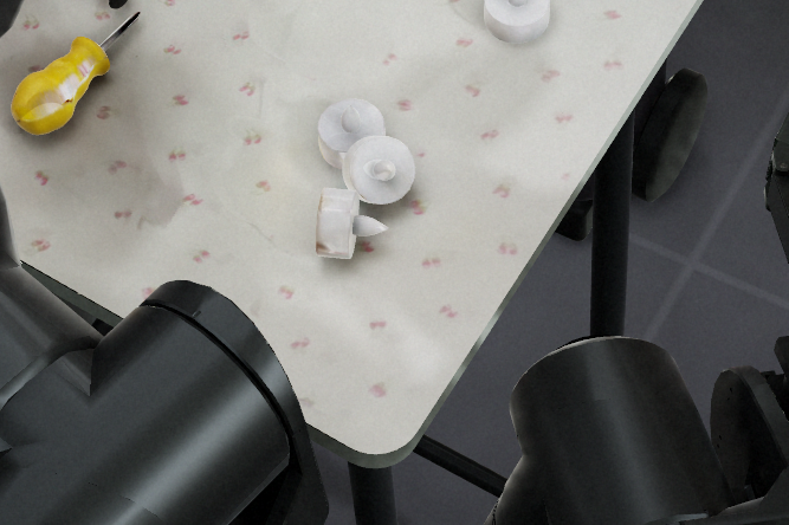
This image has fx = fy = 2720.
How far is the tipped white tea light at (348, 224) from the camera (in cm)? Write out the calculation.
Real size ≈ 4.1 cm
Endpoints: (315, 221), (389, 228)
Apparent size = √((389 - 315)² + (228 - 221)²) = 74 px
Distance = focal length × real size / apparent size = 2720 × 4.1 / 74 = 150.7 cm
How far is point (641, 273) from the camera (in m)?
2.743
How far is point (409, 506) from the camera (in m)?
2.625
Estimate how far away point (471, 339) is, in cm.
143.8
